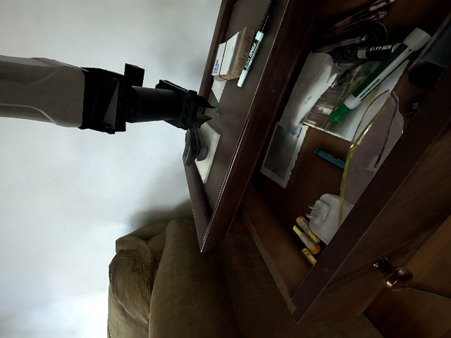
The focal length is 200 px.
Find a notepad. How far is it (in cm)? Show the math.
Pixel: (235, 60)
Edge pixels: (224, 80), (238, 31)
Size in pixels = sqrt((238 - 224)^2 + (80 - 31)^2) = 51 px
Actual size: about 10.1 cm
Depth = focal length * actual size / size in pixels = 200 * 10.1 / 51 = 39.6 cm
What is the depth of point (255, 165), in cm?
32.2
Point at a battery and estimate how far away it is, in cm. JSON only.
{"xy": [302, 222], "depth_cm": 29.7}
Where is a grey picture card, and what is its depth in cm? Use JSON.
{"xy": [277, 170], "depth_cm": 39.5}
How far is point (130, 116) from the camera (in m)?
0.309
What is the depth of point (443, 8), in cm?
19.9
